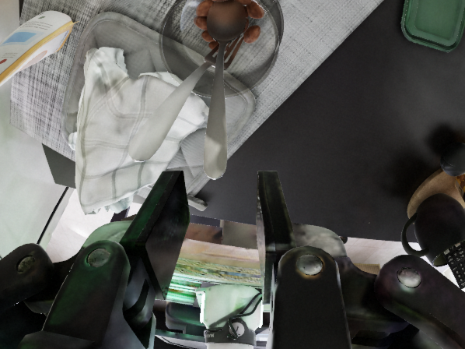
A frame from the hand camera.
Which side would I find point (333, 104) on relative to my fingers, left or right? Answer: right
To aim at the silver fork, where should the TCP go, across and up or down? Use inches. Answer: 1.4 left, then 0.4 up
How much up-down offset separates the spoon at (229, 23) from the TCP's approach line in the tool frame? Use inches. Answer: 2.8 up
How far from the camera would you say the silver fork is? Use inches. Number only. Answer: 5.1
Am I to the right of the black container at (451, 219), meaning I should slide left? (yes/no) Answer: No.
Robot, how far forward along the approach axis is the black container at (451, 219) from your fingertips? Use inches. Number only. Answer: 6.6
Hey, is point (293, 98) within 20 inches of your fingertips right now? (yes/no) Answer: Yes.
